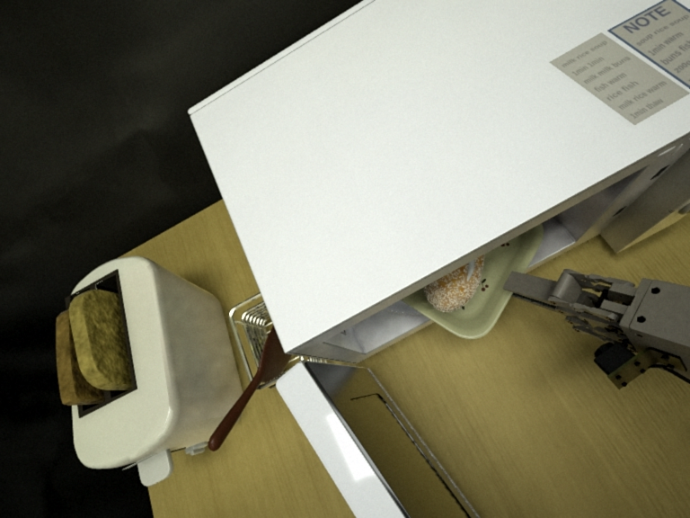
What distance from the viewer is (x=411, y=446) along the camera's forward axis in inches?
14.99

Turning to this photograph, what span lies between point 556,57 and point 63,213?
616 millimetres

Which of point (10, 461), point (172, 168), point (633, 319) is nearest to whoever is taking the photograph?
point (633, 319)

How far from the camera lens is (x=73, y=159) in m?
0.47

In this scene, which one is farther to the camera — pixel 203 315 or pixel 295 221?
pixel 203 315

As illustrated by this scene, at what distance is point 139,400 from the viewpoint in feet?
1.30

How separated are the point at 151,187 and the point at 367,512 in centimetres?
52.1

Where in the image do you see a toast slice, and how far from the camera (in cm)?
(87, 308), 39.7 cm

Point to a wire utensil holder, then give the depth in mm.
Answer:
(255, 340), 506 mm

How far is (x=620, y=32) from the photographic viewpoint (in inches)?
11.11

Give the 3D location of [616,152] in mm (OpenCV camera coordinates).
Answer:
(184, -72, 258)

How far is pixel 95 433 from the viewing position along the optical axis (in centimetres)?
39.8

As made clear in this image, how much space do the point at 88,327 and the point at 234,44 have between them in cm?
35.0

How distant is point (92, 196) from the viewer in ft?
1.74

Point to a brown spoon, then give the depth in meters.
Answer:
(269, 368), 0.452 meters

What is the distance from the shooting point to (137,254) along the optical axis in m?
0.65

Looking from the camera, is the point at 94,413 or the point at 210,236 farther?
the point at 210,236

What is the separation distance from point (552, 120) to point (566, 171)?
0.04 meters

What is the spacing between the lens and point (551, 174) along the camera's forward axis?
0.870ft

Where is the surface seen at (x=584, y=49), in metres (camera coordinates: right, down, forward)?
(0.180, -0.157, 0.286)

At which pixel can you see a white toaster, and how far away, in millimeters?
[184, 397], 407 millimeters
